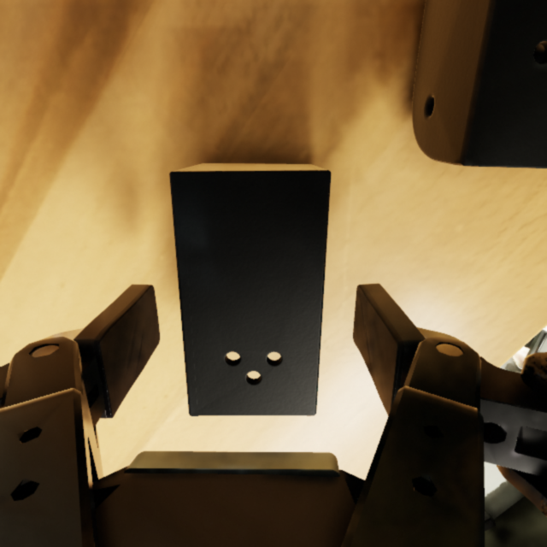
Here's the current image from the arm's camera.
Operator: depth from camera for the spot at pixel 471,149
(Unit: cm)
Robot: 9 centimeters, roughly.
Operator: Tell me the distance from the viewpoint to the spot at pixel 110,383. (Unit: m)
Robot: It's roughly 0.08 meters from the lens.
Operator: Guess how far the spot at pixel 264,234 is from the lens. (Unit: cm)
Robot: 10 centimeters or so.
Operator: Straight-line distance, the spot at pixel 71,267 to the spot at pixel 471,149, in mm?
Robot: It comes to 153 millimeters.
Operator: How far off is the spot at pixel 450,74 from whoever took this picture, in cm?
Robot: Close to 10 centimeters.
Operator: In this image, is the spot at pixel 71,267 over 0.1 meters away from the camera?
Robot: yes
